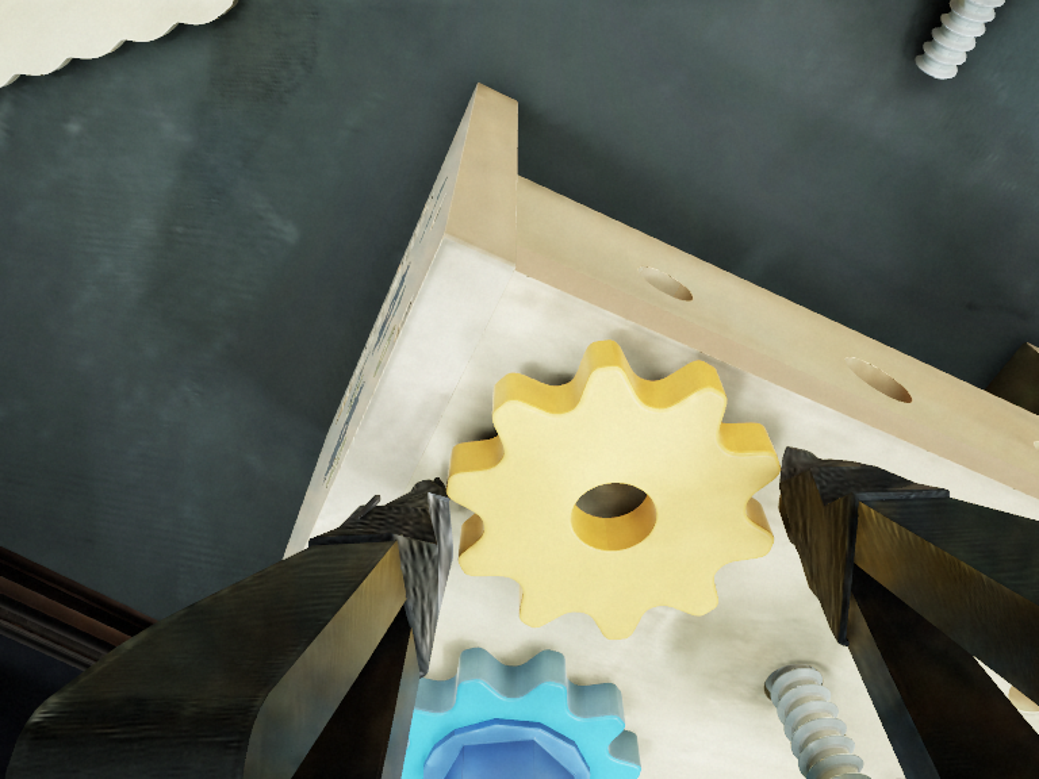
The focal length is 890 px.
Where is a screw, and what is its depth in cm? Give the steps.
Location: (934, 64)
Edges: (941, 21), (975, 43)
Apparent size = sqrt((975 - 941)**2 + (43 - 21)**2) = 40 px
Actual size ~ 1.1 cm
Depth = focal length * actual size / apparent size = 890 * 1.1 / 40 = 24.5 cm
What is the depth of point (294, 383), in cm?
29.2
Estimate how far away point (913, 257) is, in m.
0.27
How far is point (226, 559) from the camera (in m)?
0.33
